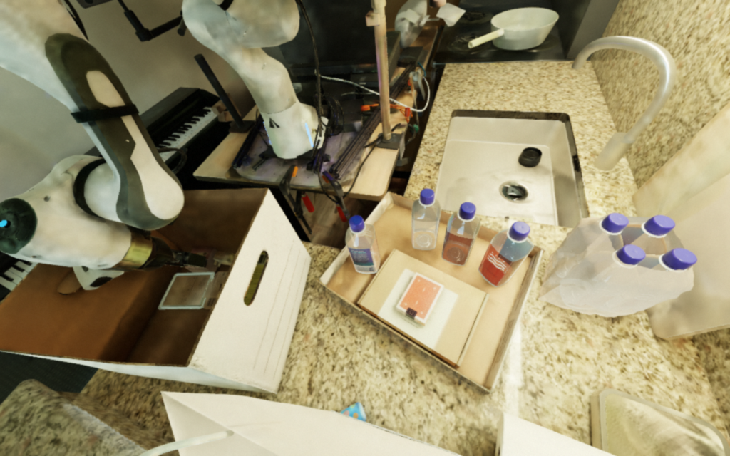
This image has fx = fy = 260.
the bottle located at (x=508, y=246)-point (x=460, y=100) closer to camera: The bottle located at (x=508, y=246)
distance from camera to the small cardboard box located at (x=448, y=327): 51.2 centimeters
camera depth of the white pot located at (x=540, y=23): 121.5 centimeters
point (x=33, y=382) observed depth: 49.2 centimeters
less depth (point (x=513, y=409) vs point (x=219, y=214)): Point (x=513, y=409)
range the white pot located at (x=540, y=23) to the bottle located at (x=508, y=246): 136.7 centimeters
